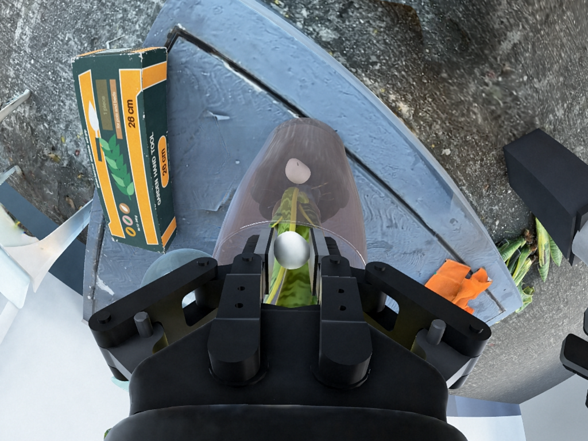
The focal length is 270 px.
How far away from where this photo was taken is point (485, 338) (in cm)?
6.4

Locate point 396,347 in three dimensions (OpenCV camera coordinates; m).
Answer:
(0.029, 0.035, 0.068)

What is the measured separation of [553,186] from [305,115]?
1.817 ft

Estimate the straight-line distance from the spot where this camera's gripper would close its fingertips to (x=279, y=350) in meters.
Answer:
0.09

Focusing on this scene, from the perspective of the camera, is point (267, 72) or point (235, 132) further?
point (235, 132)

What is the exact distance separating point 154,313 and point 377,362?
71mm

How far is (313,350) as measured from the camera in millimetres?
67

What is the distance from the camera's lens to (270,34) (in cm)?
23.9

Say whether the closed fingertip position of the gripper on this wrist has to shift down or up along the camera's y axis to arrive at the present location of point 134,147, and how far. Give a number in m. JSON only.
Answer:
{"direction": "up", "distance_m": 0.098}

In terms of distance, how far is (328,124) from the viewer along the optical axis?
0.30 meters

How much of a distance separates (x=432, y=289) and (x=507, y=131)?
18.94 inches

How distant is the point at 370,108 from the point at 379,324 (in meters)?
0.25

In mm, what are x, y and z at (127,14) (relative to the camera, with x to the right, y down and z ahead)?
(-389, -481, 430)

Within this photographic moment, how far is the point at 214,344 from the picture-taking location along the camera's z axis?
57mm

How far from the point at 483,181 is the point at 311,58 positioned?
2.137 ft

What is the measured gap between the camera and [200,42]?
247mm

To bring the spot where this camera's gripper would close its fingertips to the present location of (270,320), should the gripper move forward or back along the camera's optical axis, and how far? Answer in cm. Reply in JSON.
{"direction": "back", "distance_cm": 7.5}

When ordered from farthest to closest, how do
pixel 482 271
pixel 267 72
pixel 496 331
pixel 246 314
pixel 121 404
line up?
pixel 496 331 → pixel 121 404 → pixel 482 271 → pixel 267 72 → pixel 246 314

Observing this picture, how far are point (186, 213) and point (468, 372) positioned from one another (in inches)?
15.95

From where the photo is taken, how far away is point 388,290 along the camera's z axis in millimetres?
97

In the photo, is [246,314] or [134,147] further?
[134,147]

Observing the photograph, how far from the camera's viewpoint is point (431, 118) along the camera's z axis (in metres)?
0.56

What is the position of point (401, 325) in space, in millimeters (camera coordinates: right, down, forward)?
(40, 39, 92)

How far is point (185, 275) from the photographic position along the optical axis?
0.323 feet

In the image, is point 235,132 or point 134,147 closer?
point 134,147

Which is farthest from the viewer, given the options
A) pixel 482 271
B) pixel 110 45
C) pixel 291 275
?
pixel 110 45

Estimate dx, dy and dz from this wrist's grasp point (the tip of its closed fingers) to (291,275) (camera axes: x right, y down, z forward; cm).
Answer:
(0.0, 2.3, 3.6)
